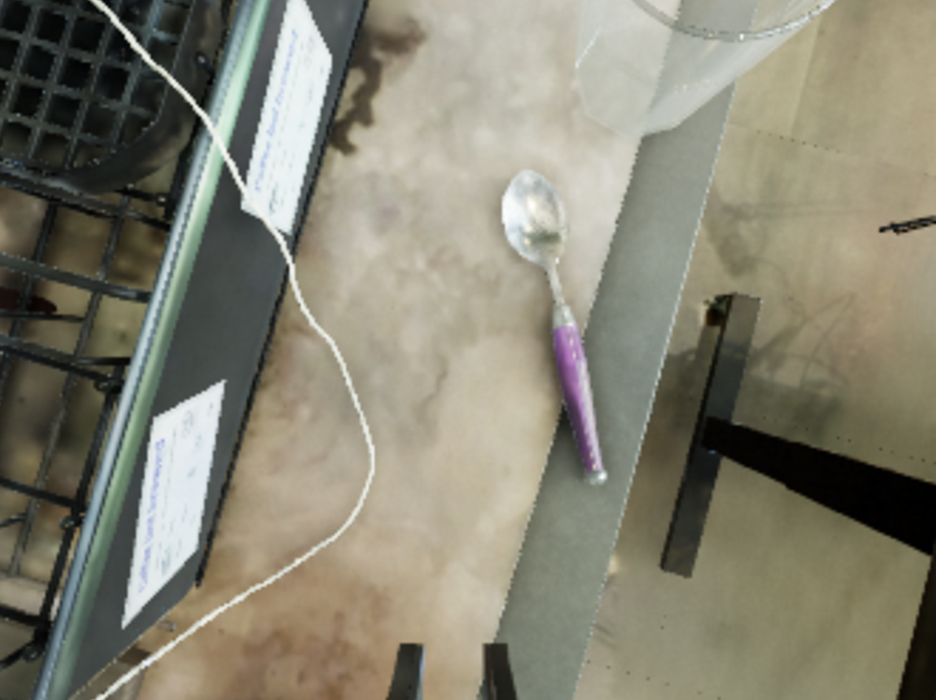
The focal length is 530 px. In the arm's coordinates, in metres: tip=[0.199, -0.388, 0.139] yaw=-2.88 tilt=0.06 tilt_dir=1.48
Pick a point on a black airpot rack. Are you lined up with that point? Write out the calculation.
Black airpot rack: pixel (171, 426)
Going straight down, the gripper lands at: (469, 512)
Offset right in the image ≈ -0.117 m
Offset up in the image ≈ 0.057 m
Image right, in the arm's axes = (cos(yaw), sin(yaw)) = (cos(-2.88), sin(-2.88)) = (-0.966, -0.259)
Image up, in the arm's axes = (-sin(yaw), cos(yaw)) = (0.259, -0.966)
Move = offset right × image right + offset up × image up = -0.117 × (-0.966, -0.259) + 0.057 × (0.259, -0.966) = (0.128, -0.025) m
Target = tip + move = (0.199, -0.388) + (0.128, -0.025) = (0.327, -0.413) m
Length of the move = √(0.128² + (-0.025)²) = 0.130 m
Lined up (within 0.02 m)? 0.130 ≥ 0.02, so no
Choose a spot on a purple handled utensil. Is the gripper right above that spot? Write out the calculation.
Purple handled utensil: pixel (520, 208)
Going straight down, the gripper lands at: (469, 512)
Offset right in the image ≈ 0.027 m
Offset up in the image ≈ 0.164 m
Image right, in the arm's axes = (cos(yaw), sin(yaw)) = (cos(-2.88), sin(-2.88)) = (-0.966, -0.259)
Image up, in the arm's axes = (-sin(yaw), cos(yaw)) = (0.259, -0.966)
Move = offset right × image right + offset up × image up = 0.027 × (-0.966, -0.259) + 0.164 × (0.259, -0.966) = (0.016, -0.165) m
Target = tip + move = (0.199, -0.388) + (0.016, -0.165) = (0.215, -0.553) m
Length of the move = √(0.016² + (-0.165)²) = 0.166 m
Lined up (within 0.02 m)? 0.166 ≥ 0.02, so no
